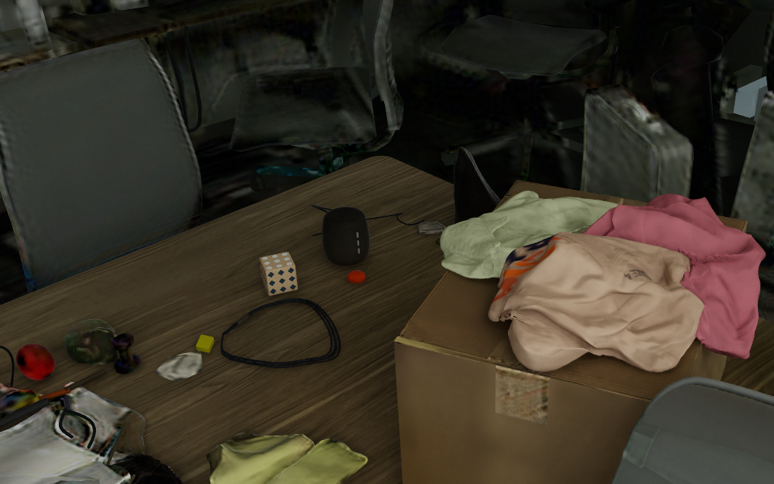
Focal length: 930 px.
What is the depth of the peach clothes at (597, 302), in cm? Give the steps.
True size ≈ 24.7 cm
Endpoints: (492, 302), (702, 302)
Apparent size = 702 - 492 = 210 px
Distance from the camera = focal length × true size / apparent size = 930 × 24.7 / 210 = 109.4 cm
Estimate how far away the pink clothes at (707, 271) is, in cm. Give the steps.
True size ≈ 20.5 cm
Endpoints: (637, 206), (758, 319)
Apparent size = √((758 - 637)² + (319 - 206)²) = 166 px
Distance from the camera = focal length × true size / apparent size = 930 × 20.5 / 166 = 114.8 cm
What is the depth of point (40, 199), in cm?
199.0
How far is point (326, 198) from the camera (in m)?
2.058
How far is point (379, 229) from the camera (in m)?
1.922
